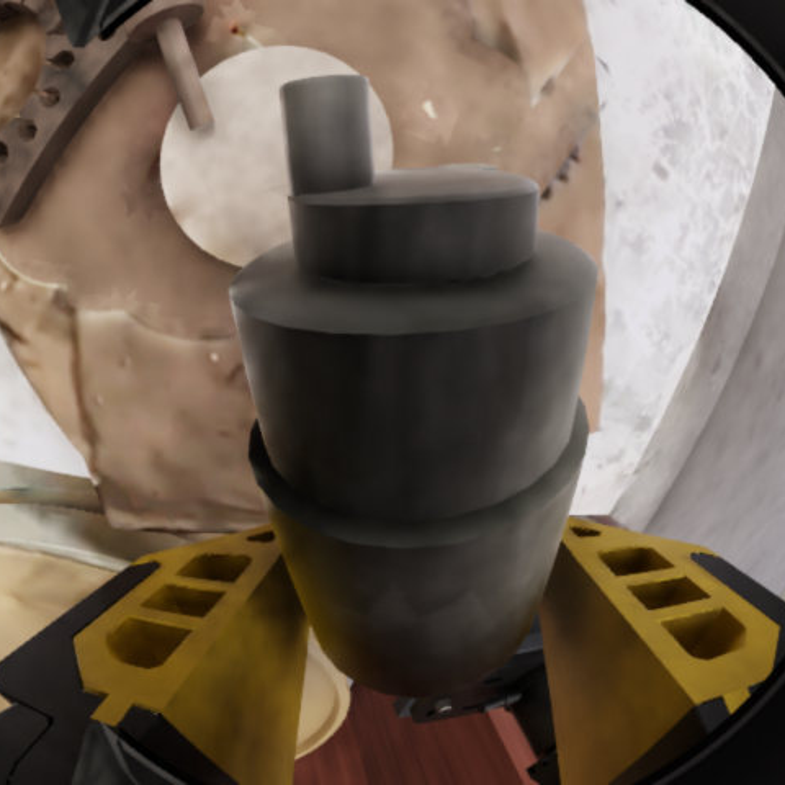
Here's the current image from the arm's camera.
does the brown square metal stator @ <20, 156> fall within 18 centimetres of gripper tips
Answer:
Yes.
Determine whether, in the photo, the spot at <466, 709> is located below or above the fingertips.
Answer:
Below.
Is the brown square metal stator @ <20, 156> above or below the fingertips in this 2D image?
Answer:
Above.
